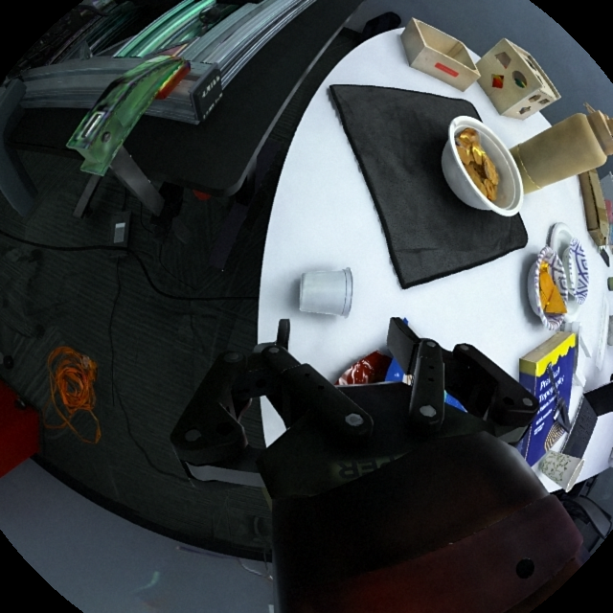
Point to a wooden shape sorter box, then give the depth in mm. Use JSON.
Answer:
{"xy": [511, 108], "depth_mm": 322}

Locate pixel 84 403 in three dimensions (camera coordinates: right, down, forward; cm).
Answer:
(-101.1, 44.3, 82.8)

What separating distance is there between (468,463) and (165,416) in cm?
115.1

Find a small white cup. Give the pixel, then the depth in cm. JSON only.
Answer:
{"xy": [319, 290], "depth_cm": 23.2}

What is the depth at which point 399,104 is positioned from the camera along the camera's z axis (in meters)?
0.297

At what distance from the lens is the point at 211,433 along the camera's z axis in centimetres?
6.9

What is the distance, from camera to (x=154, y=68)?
3.55 inches

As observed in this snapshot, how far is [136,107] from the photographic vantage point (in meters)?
0.103

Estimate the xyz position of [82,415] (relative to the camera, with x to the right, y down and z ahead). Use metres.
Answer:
(-1.039, 0.505, 0.822)

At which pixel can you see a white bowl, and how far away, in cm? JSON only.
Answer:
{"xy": [510, 170], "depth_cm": 27.6}

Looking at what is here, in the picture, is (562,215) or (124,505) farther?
(124,505)

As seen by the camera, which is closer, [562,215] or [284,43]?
[284,43]

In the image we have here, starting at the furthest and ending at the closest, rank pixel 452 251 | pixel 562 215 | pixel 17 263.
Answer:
pixel 17 263, pixel 562 215, pixel 452 251

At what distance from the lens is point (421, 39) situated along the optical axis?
25.1 centimetres

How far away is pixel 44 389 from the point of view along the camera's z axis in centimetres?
77.4

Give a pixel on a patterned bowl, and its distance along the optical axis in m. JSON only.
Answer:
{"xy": [578, 278], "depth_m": 0.388}

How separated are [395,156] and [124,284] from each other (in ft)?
3.432

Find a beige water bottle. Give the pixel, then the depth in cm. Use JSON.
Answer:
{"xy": [554, 148], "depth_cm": 22.0}

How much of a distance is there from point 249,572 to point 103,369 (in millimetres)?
1214

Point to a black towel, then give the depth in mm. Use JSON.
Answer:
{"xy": [391, 117], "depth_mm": 292}

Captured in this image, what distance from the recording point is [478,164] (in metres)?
0.281

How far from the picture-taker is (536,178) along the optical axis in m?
0.286

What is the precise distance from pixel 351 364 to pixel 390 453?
0.715 ft
